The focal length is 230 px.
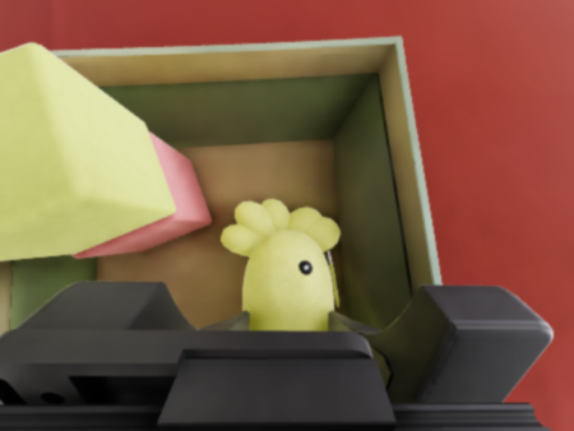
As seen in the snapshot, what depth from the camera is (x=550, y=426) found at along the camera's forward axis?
7.02 inches

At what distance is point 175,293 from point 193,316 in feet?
0.076

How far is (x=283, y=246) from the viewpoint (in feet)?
0.442

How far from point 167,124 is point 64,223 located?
0.393ft

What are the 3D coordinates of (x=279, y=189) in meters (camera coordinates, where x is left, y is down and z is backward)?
(0.005, -0.023, -0.192)

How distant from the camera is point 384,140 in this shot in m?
0.148

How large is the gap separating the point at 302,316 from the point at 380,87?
0.522ft

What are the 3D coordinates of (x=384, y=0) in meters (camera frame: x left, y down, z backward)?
(-0.098, -0.214, -0.208)

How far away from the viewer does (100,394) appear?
4.1 centimetres

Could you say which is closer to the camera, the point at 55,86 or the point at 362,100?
the point at 55,86

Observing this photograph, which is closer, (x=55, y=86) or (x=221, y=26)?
(x=55, y=86)

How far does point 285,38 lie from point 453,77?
0.165 metres

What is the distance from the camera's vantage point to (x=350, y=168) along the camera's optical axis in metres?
0.177

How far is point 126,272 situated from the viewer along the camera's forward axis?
0.627 feet

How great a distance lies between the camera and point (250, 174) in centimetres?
19.4

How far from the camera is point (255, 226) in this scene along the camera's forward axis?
152mm

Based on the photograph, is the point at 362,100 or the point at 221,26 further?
the point at 221,26
